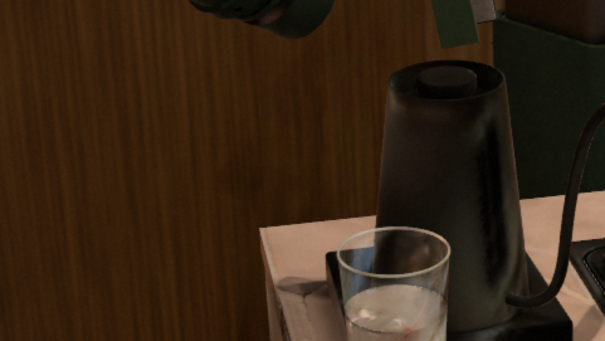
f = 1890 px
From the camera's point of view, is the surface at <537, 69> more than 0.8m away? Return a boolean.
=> True
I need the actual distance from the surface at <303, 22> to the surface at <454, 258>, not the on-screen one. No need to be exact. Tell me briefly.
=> About 0.2m, straight-line.
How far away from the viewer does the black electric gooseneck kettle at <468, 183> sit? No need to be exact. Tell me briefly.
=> I'd estimate 1.2m.
